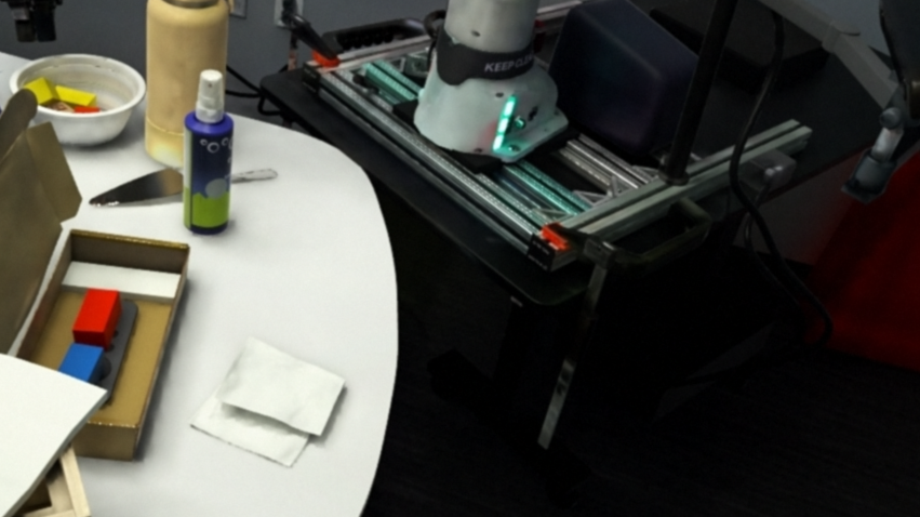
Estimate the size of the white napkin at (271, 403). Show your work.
True span: about 10.3 cm
Edge pixels: (222, 381), (324, 427)
Span in pixels = sqrt((324 - 222)^2 + (427 - 381)^2) = 112 px
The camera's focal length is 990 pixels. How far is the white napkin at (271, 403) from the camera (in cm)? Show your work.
Depth = focal length * true span / span in pixels = 990 * 10.3 / 112 = 91.0 cm
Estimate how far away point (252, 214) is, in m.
1.171
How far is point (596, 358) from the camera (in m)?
2.035
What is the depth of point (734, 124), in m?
1.584
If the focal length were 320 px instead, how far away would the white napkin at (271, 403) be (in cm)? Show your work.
Depth = focal length * true span / span in pixels = 320 * 10.3 / 112 = 29.4 cm
